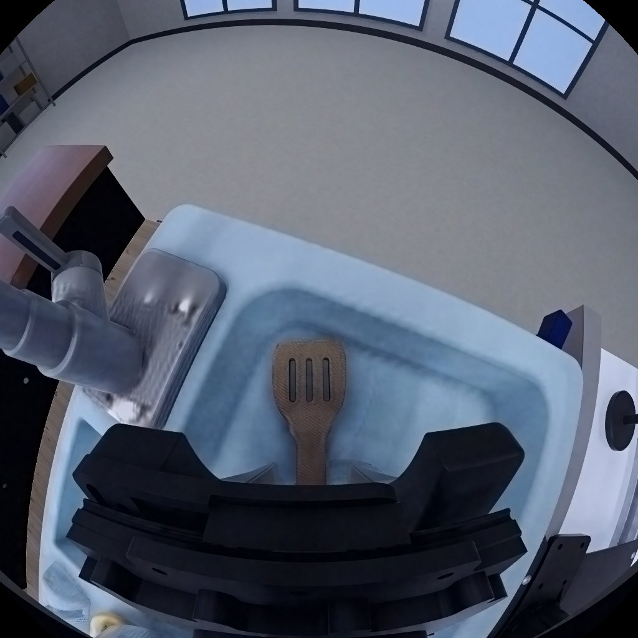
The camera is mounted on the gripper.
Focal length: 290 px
**Question:** At what distance from the camera does the brown wooden slotted spatula near (317, 422) appear? Answer in m. Digits only.
**Answer:** 0.156

**Question:** Distance of the surface at (214, 234) from the lens? Answer in m. Digits only.
**Answer:** 0.136

**Question:** Tell me the distance between the camera and the surface at (172, 227). Answer in m. Digits only.
**Answer:** 0.137

**Question:** Out of the surface at (121, 379) and the surface at (222, 279), which one is the farther away?
**Answer:** surface at (222, 279)

**Question:** What's the range from the camera to the surface at (504, 332)? Answer in m. Digits only.
**Answer:** 0.122

